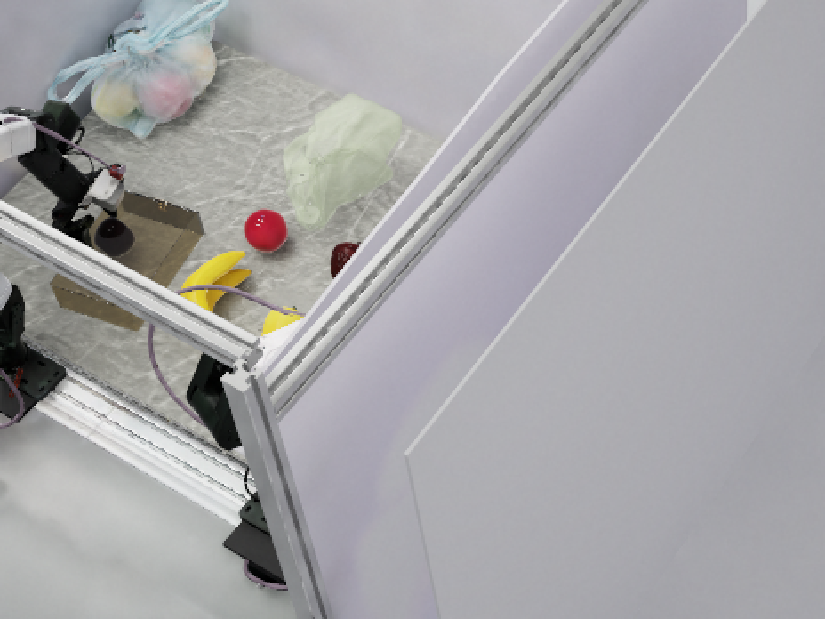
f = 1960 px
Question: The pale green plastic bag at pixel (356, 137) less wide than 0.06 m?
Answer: Nope

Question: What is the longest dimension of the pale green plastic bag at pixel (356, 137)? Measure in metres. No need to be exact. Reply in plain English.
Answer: Looks like 0.2 m.

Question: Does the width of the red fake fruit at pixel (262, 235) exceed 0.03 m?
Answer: Yep

